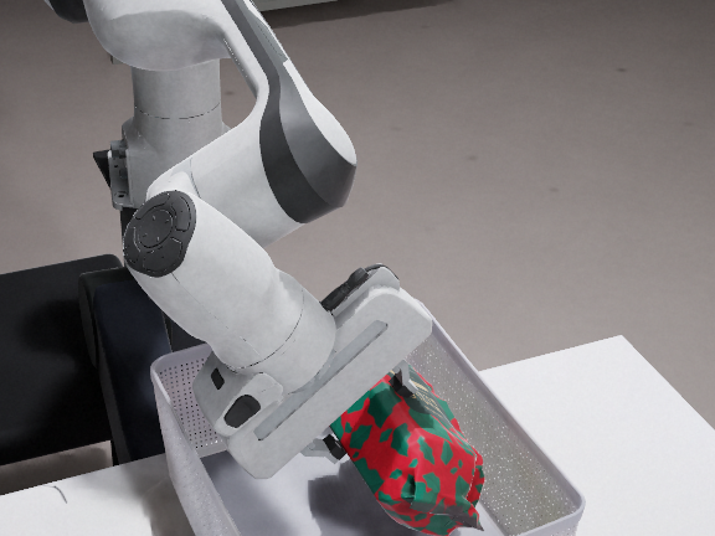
Query: How much distance separates the camera from point x=41, y=253 (m)? Number only.
Result: 3.15
Query: From the camera, how far is point x=276, y=111 (m)? Number only.
Result: 1.17
Query: Which one is more distant from the lens: point x=706, y=436 or point x=267, y=46?
Result: point x=706, y=436
Query: How far from the camera would you say point x=379, y=230 is (m)? Number only.
Result: 3.26
Query: From where this photo was taken, how far away is point x=24, y=329 (m)? Number only.
Result: 2.16
Query: Tell me the distance from the camera to point x=555, y=256. Use m. Number only.
Result: 3.18
Query: Can you measure point x=379, y=230 to point x=41, y=253 (m)? Number only.
Result: 0.72
